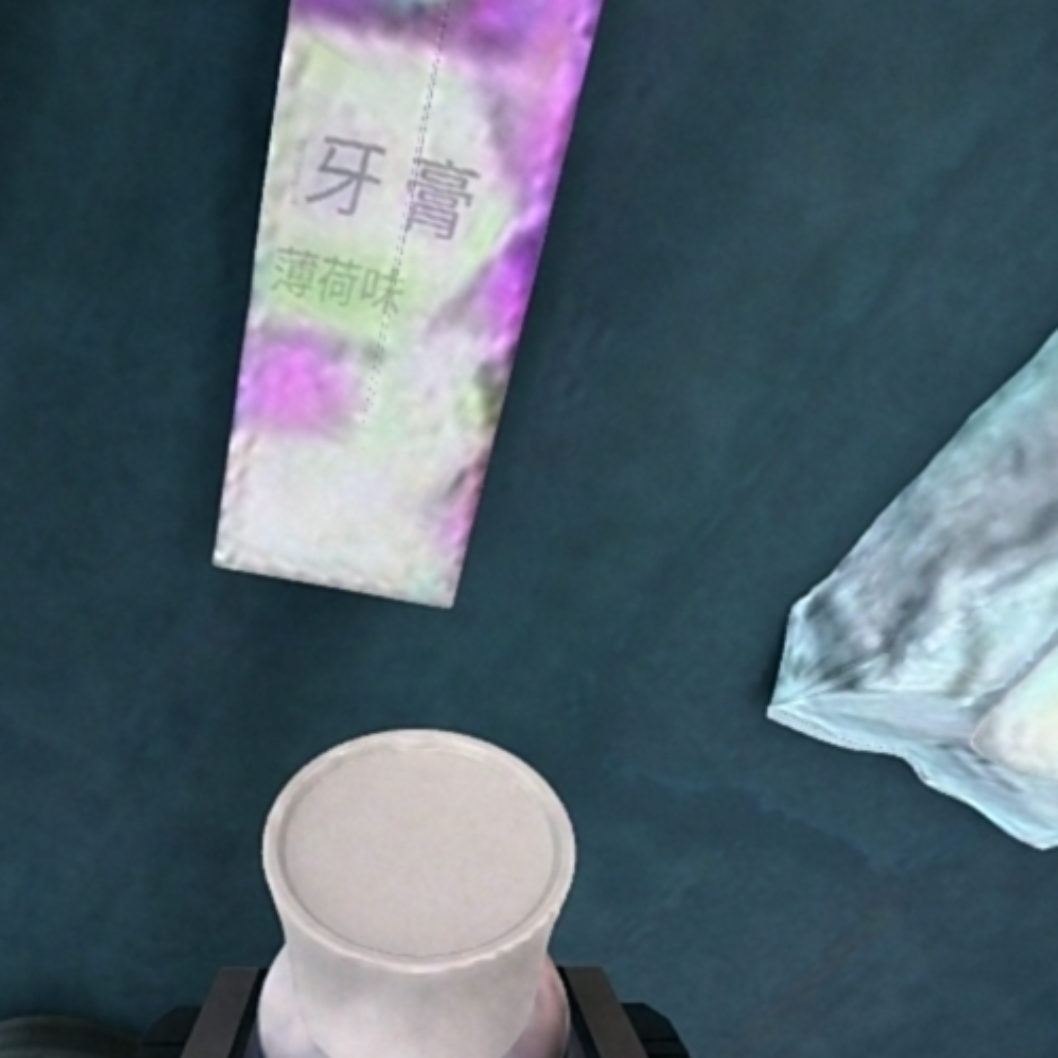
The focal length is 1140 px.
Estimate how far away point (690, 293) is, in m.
0.266
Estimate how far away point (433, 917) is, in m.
0.106
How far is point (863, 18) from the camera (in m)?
0.237
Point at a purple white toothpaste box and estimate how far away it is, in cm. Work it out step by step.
Location: (395, 115)
Endpoints: (254, 251), (527, 302)
Size in pixels = √((527 - 254)² + (302 - 251)²) = 278 px
Actual size ≈ 5.4 cm
Distance from the camera = focal length · actual size / size in pixels = 1140 · 5.4 / 278 = 22.1 cm
